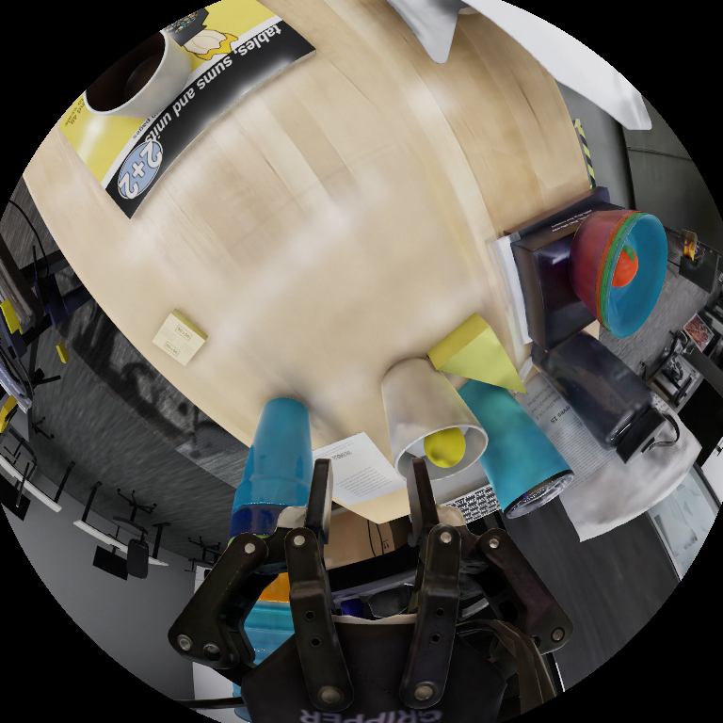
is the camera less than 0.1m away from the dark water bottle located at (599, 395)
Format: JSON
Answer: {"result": false}
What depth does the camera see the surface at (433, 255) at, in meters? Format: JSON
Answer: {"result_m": 0.240}
